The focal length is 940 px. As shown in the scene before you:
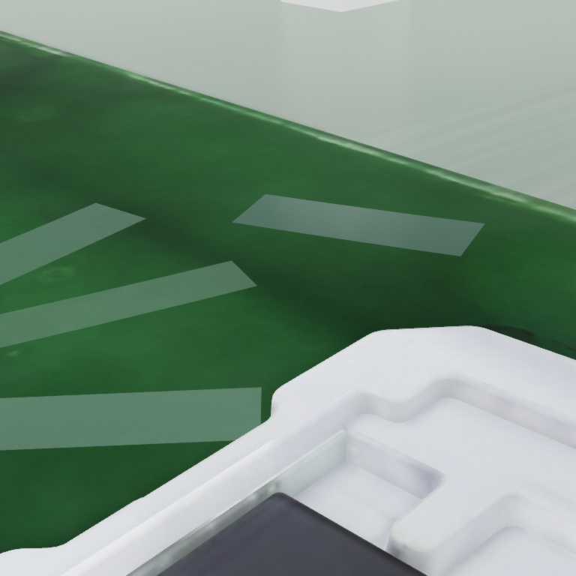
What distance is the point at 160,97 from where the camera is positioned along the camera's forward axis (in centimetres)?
37.5

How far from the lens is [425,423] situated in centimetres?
15.3

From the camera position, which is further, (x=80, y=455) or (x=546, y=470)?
(x=80, y=455)

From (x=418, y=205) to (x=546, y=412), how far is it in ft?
0.402

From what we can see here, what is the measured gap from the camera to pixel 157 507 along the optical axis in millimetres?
130

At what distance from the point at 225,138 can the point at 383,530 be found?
208 mm

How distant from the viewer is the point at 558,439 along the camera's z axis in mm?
147

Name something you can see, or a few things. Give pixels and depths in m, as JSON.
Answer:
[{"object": "clear film strip", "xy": [64, 420], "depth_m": 0.171}]

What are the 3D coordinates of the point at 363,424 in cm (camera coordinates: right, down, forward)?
(1.2, 2.2, 15.4)

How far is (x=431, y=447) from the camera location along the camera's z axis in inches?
5.80

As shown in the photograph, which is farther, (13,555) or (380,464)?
(380,464)

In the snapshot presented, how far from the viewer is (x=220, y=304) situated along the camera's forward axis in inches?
8.42

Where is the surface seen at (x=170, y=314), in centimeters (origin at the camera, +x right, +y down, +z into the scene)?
(-2.6, 0.6, 21.1)

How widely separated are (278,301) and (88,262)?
2.15 inches

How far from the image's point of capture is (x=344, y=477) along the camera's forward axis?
150mm

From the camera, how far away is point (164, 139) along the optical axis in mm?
327

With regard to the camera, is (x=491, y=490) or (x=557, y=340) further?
(x=557, y=340)

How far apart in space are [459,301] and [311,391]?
67 millimetres
